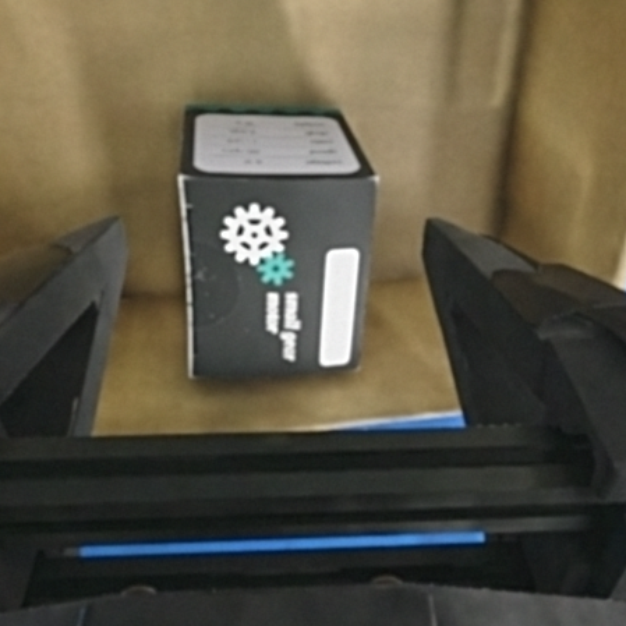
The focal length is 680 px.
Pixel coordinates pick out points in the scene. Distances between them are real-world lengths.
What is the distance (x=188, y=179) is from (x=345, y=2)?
0.077 m

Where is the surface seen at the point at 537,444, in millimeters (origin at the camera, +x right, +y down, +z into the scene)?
(30, 17, 91)

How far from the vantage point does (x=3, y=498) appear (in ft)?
0.282

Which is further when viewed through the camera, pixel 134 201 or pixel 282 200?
pixel 134 201

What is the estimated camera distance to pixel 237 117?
0.190m

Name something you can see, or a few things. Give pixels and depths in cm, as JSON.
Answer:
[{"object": "black box", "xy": [246, 166], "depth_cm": 16.0}]

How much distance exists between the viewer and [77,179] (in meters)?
0.207

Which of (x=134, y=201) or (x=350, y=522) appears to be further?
(x=134, y=201)

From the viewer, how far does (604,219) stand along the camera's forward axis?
6.71 inches

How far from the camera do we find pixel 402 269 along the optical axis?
0.790ft

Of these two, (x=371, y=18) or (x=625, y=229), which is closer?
(x=625, y=229)

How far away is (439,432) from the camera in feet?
0.304

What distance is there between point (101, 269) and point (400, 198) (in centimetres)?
11.4

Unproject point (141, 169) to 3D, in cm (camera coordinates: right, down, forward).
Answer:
(-5.2, -4.4, 20.7)

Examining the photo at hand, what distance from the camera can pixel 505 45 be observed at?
201 mm

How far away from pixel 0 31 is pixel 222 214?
0.084 meters

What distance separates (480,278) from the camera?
0.120m

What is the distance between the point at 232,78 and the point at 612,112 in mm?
105
